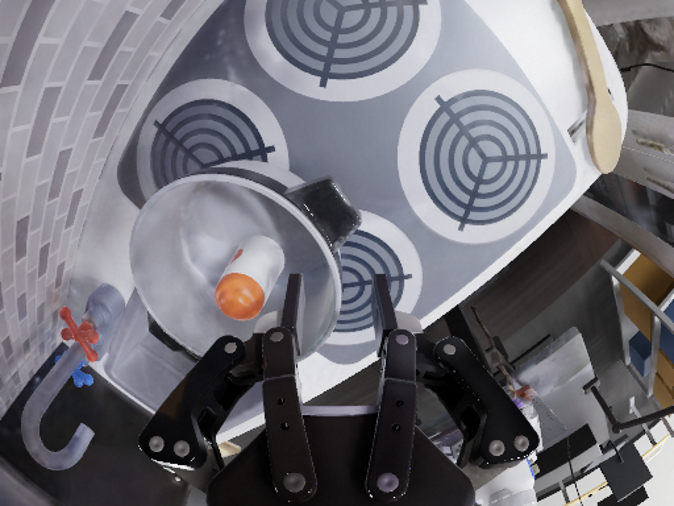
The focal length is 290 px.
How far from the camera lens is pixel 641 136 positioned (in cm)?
35.0

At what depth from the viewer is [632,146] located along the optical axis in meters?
0.403

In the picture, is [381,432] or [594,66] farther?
[594,66]

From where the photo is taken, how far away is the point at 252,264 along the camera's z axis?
16.3 cm

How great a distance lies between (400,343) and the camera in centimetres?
10.8

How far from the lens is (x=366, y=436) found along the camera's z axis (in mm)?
80

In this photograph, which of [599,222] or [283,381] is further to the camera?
[599,222]

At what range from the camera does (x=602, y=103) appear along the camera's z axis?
0.417 ft

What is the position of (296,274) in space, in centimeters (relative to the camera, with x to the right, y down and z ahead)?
(-2.0, 1.1, 14.5)

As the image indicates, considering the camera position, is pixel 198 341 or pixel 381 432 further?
pixel 198 341

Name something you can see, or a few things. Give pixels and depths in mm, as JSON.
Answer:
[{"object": "red tap handle", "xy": [80, 335], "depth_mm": 179}, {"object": "faucet", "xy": [75, 446], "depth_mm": 163}, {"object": "wooden spoon", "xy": [604, 145], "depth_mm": 142}]

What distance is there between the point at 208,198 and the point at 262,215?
0.040 meters

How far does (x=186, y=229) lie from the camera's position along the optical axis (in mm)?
192

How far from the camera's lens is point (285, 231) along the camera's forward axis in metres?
0.191

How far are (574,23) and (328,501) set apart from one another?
0.911 feet

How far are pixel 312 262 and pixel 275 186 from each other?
0.273 feet

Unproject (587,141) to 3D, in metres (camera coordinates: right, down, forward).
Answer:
(0.182, -0.081, 0.147)

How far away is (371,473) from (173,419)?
6.6 cm
